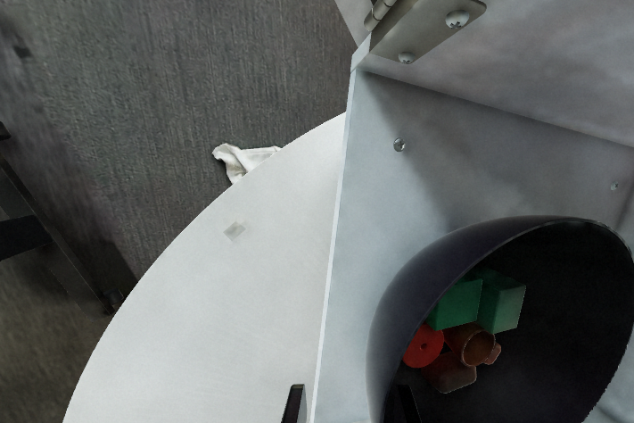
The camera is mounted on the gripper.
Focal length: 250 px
Q1. What's the approach-axis offset to the spot at (387, 138) from the fingertips?
A1. 5.5 cm more.

Q2. Figure out the distance from the fingertips to the spot at (442, 172).
A2. 13.8 cm away.

Q3. Check the distance from my fingertips to the spot at (546, 55).
A3. 16.8 cm.

